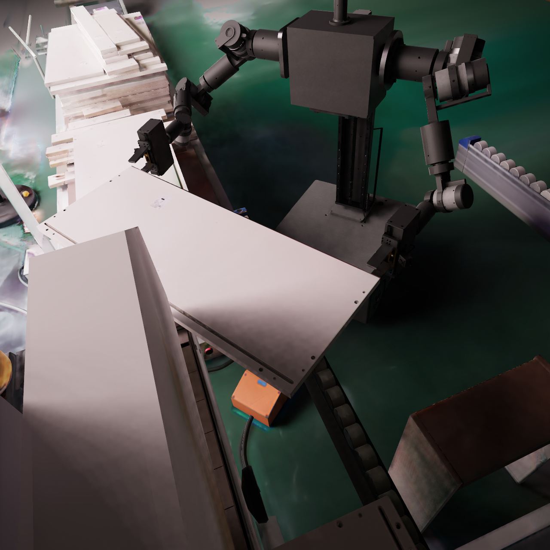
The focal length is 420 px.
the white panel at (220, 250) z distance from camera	101.5 centimeters.
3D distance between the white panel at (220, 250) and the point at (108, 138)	105.6 centimeters.
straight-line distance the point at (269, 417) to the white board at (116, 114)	158.4 centimeters.
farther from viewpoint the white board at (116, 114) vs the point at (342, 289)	The white board at (116, 114).
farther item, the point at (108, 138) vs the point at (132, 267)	The point at (108, 138).
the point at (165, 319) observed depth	67.9 centimeters.
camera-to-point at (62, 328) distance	42.6 centimeters.
